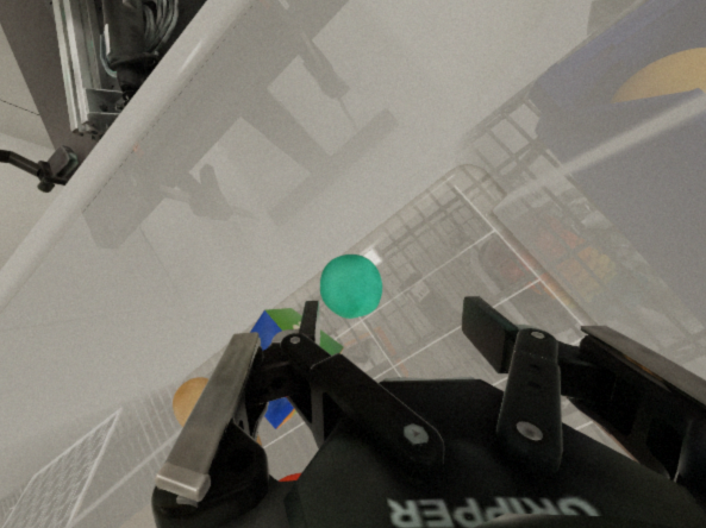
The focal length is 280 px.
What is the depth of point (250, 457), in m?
0.07
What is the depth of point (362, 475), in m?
0.06
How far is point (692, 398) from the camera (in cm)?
7.1
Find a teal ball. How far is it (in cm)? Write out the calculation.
Position in the image: (356, 281)
Edge pixels: (351, 254), (351, 318)
Size in pixels = 318 - 254 = 64 px
True size ≈ 6.4 cm
Depth = focal length * true size / size in pixels = 280 * 6.4 / 64 = 28.0 cm
